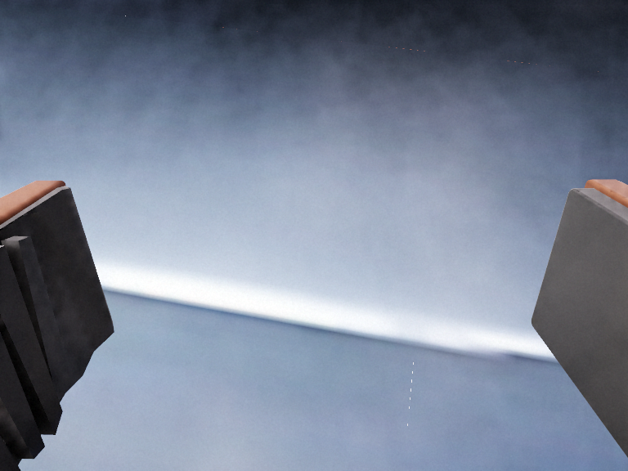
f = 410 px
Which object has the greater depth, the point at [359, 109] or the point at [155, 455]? Of the pair the point at [359, 109] and the point at [155, 455], the one farther out is the point at [359, 109].
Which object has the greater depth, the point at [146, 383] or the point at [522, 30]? Of the pair the point at [146, 383] and the point at [522, 30], the one farther out is the point at [522, 30].
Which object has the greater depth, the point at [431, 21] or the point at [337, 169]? Of the pair the point at [431, 21] and the point at [337, 169], the one farther out is the point at [431, 21].
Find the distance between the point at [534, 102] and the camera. The depth of the point at [534, 102] is 604 mm.
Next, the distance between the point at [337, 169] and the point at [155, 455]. The distance of the point at [337, 169] from the point at [155, 455] is about 407 mm.
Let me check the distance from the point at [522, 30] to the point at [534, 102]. The real-world distance between the point at [522, 30] and the point at [534, 102] is approximately 140 mm.
